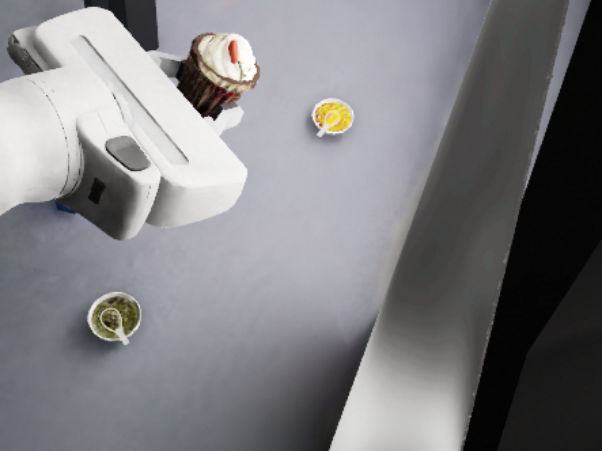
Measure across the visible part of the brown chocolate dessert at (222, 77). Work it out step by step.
True size ≈ 5.8 cm
Edges: (192, 40), (240, 99)
Apparent size = √((240 − 192)² + (99 − 40)²) = 76 px
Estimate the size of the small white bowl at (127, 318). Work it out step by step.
True size ≈ 4.2 cm
Edges: (103, 339), (126, 293)
Apparent size = √((126 − 103)² + (339 − 293)²) = 51 px
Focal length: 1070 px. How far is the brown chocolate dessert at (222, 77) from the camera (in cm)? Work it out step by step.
Depth = focal length × true size / apparent size = 1070 × 5.8 / 76 = 81.7 cm
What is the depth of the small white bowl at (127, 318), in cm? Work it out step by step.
Depth = focal length × true size / apparent size = 1070 × 4.2 / 51 = 88.1 cm
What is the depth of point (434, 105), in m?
1.061
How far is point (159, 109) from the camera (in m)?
0.793
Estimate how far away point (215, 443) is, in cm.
85.4
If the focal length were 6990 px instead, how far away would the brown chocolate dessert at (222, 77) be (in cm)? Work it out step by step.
Depth = focal length × true size / apparent size = 6990 × 5.8 / 76 = 533.4 cm
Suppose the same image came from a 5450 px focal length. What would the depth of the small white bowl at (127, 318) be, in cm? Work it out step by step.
Depth = focal length × true size / apparent size = 5450 × 4.2 / 51 = 448.8 cm
